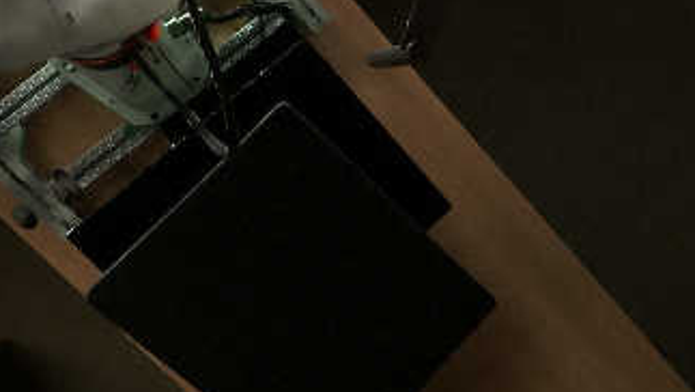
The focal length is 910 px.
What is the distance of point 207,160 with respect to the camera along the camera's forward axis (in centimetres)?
135.5

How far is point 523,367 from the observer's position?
1550 mm

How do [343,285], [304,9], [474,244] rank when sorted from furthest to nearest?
[474,244]
[304,9]
[343,285]

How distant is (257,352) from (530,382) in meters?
0.50

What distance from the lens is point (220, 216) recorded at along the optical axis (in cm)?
128.7

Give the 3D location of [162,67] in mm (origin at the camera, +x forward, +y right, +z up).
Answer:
(1312, -245, 175)

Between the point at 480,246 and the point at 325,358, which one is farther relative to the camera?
the point at 480,246

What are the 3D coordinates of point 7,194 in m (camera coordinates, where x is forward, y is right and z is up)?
(1.444, -0.478, 0.004)

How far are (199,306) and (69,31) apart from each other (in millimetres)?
442

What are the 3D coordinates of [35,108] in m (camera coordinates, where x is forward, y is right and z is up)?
(1.397, -0.429, 0.125)

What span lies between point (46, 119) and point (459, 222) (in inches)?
25.05

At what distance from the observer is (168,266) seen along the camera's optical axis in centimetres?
129.2

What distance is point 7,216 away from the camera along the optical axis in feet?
4.75

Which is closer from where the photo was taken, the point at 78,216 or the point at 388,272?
the point at 388,272

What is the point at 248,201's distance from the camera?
128.7 cm

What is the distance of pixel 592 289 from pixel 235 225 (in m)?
0.64

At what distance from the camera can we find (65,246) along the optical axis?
1460 mm

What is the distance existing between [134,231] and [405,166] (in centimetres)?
38.7

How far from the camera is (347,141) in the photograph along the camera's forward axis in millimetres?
1370

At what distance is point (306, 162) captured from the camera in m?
1.29

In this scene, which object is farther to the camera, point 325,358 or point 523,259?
point 523,259

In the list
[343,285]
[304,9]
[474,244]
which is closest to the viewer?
[343,285]

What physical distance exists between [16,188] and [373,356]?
21.87 inches
